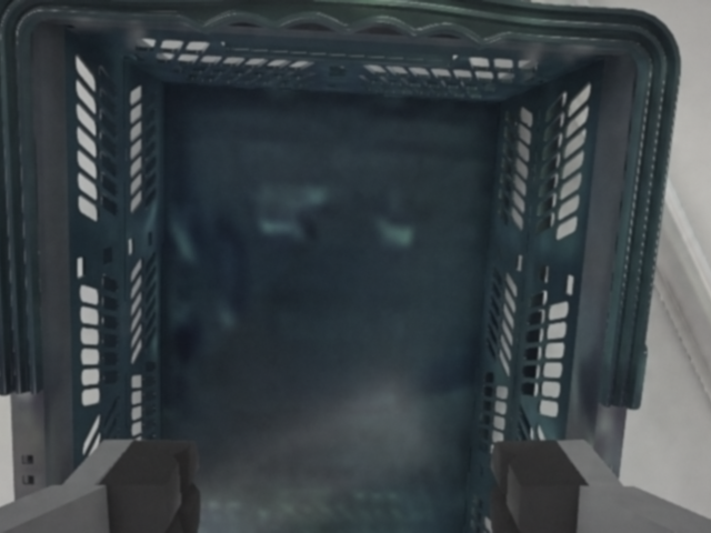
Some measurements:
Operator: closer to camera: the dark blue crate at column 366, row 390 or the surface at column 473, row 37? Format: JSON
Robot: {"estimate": "surface at column 473, row 37"}
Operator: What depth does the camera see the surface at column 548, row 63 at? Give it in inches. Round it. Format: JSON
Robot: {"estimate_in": 9}
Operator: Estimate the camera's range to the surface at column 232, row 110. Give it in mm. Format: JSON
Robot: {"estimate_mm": 329}
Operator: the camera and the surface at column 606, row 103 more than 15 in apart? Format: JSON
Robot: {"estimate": false}
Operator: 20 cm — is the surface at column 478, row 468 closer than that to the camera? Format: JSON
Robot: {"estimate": false}
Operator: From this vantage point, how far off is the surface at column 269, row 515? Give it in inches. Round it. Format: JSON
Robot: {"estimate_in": 14}
